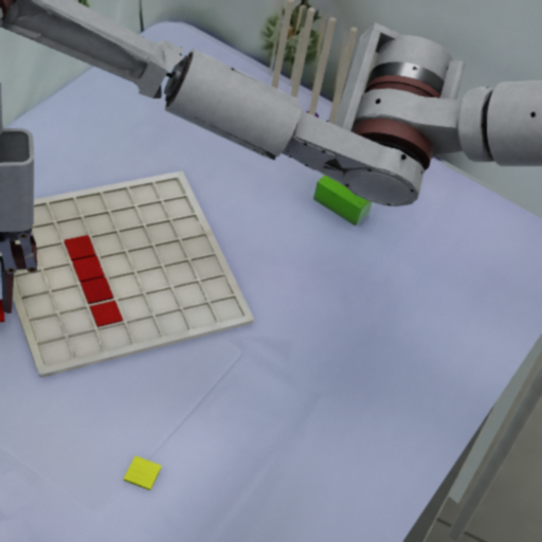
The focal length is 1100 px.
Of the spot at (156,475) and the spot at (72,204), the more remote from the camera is the spot at (72,204).
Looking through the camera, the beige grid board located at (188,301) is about 1097 millimeters away.
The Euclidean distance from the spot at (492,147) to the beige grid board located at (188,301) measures 377 millimeters.
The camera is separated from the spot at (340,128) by 872 millimeters.
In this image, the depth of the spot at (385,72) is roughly 909 millimeters.
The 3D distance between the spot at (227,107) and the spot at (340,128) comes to 95 millimeters.
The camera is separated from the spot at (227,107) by 842 millimeters.
